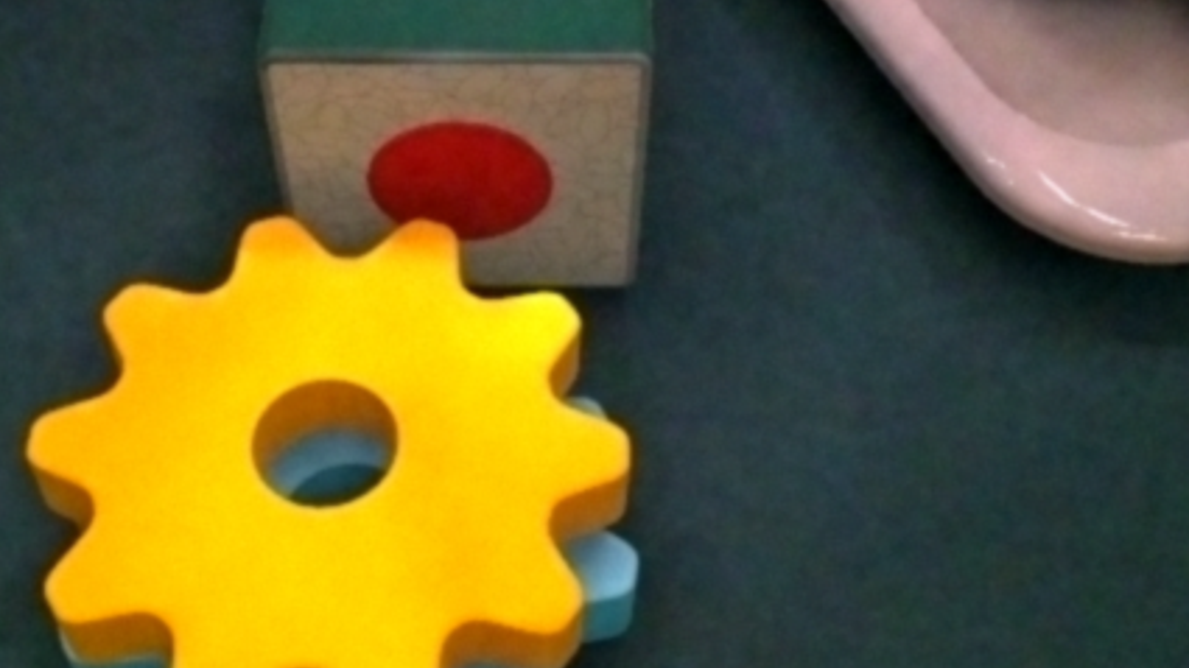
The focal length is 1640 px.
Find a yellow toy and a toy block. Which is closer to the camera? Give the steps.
Yellow toy: pixel (244, 635), depth ≈ 13.4 cm
Toy block: pixel (367, 129), depth ≈ 15.8 cm
Compare the depths: 13.4 < 15.8
Closer: yellow toy
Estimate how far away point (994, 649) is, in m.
0.15
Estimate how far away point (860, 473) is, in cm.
16.5
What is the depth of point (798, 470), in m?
0.17
